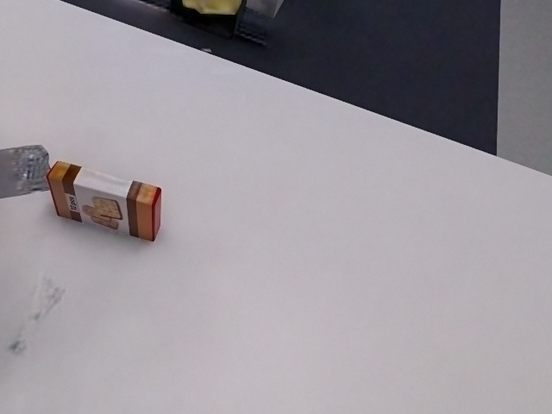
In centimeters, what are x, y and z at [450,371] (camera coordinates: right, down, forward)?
(12.9, 12.1, 36.3)

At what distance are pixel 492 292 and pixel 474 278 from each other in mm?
18

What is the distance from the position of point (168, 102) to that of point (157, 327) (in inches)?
8.59

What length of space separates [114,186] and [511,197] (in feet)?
1.22

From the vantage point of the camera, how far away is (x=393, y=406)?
1.109 ft

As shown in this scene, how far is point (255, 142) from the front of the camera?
1.469 feet

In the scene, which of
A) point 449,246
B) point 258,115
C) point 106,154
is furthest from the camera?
point 258,115

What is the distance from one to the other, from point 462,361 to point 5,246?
34.5cm

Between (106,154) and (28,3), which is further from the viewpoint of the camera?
(28,3)

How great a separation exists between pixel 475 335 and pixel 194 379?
8.65 inches

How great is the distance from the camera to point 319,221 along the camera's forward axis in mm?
413

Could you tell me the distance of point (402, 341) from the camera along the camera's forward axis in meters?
0.37

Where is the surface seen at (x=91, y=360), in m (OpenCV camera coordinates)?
(-0.118, 0.099, 0.311)

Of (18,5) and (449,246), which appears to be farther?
(18,5)

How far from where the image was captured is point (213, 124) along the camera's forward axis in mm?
449

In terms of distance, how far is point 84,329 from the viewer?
0.32m

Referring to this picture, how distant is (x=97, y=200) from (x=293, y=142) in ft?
0.64

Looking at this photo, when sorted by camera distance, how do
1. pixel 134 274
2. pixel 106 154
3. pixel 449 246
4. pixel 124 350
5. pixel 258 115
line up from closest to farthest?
pixel 124 350, pixel 134 274, pixel 106 154, pixel 449 246, pixel 258 115

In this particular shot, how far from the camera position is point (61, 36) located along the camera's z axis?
18.52 inches

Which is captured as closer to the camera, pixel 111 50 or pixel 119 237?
pixel 119 237

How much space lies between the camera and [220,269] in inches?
14.46

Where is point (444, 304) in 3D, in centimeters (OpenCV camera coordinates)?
(13.5, 7.8, 39.4)

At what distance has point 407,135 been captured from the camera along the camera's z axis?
0.50m
